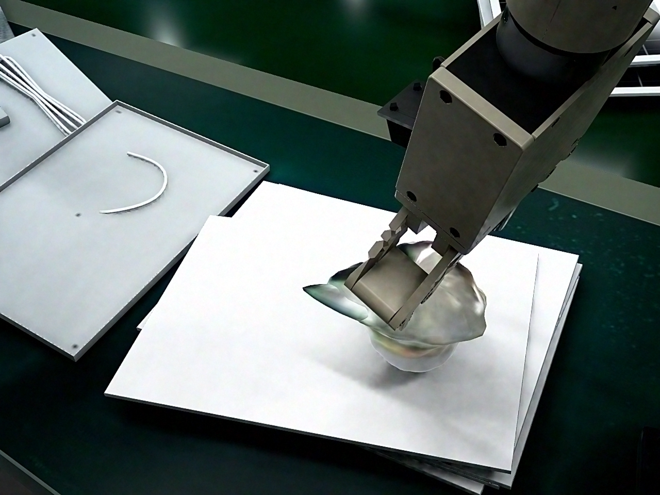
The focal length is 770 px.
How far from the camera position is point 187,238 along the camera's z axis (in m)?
0.631

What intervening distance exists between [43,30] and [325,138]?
45.7 cm

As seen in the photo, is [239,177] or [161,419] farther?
[239,177]

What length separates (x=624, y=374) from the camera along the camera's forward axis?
0.497 m

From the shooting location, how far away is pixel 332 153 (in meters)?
0.707

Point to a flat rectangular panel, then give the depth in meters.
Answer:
(478, 490), 0.439 meters

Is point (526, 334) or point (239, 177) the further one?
point (239, 177)

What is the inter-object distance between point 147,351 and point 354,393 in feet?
0.476

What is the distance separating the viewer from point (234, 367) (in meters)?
0.495

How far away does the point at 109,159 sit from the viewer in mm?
697

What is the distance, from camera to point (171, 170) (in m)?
0.689

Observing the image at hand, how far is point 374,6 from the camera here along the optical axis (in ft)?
3.165

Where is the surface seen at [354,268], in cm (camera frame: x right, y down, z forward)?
(1.4, 1.2, 45.2)

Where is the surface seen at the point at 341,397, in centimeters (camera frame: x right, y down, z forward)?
(0.7, 9.2, 47.0)

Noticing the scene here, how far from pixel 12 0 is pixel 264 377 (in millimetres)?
791

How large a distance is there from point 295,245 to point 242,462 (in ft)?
0.561

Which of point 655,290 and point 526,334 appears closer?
point 526,334

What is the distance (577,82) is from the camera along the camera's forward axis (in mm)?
251
